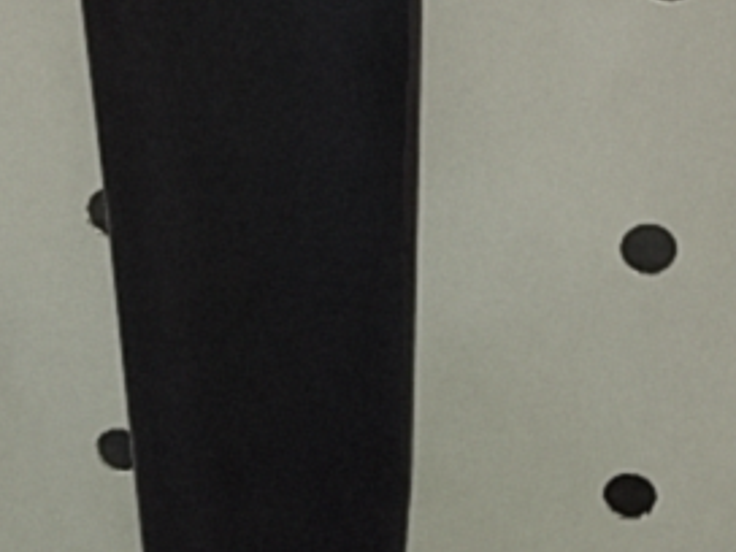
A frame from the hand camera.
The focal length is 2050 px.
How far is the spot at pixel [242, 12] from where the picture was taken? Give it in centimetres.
11.9
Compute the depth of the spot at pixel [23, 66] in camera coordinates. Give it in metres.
0.218
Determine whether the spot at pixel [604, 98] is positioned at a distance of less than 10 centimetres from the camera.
No
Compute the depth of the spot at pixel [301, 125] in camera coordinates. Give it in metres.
0.123
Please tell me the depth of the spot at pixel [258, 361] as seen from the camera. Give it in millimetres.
129
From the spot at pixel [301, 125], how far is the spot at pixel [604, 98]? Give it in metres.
0.092
